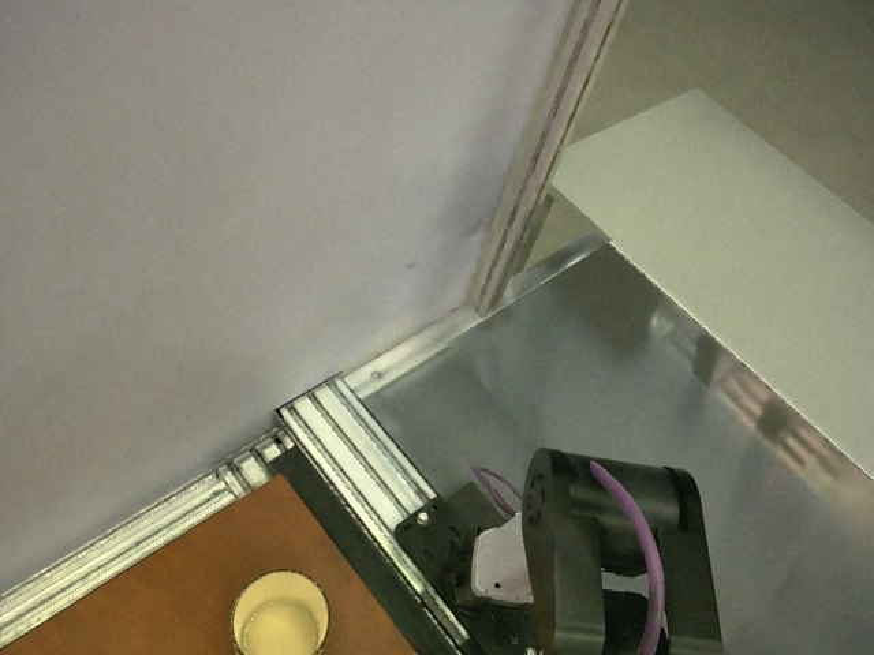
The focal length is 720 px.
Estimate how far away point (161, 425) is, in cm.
71.4
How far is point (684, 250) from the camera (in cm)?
122.4
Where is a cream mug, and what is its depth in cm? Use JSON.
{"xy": [299, 607], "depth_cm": 73.9}
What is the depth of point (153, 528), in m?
0.779
